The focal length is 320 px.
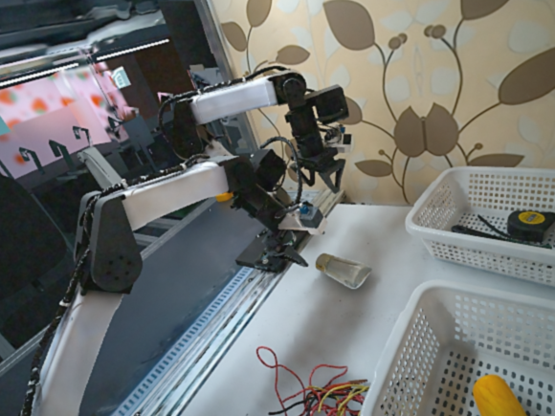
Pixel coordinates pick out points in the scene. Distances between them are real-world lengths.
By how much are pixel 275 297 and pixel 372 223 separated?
331 mm

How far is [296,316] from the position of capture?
654mm

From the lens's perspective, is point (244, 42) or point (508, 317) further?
point (244, 42)

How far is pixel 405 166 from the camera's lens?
88.4cm

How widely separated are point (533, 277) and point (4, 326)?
2044mm

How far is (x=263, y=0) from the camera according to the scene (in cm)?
83.8

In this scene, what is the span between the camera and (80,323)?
16.25 inches

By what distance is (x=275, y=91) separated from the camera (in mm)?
633

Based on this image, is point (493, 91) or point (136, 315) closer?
point (493, 91)

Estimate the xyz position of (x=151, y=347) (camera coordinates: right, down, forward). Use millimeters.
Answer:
(-277, 307, 696)

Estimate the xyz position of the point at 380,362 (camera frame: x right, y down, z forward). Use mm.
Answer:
(130, 196, 405)

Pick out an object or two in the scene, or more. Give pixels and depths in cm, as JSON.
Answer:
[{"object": "translucent bottle", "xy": [339, 265], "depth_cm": 67.7}, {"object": "white plastic basket", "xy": [423, 297], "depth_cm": 47.7}, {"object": "toy vegetable", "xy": [504, 413], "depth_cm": 36.7}]

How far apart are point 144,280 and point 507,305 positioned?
0.872 m

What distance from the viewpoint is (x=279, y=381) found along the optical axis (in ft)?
1.782

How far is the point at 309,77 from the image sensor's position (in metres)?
0.889

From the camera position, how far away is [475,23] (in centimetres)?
63.8

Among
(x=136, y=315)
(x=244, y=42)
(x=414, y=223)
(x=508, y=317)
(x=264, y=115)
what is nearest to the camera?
(x=508, y=317)

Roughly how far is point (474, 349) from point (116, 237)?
1.759ft
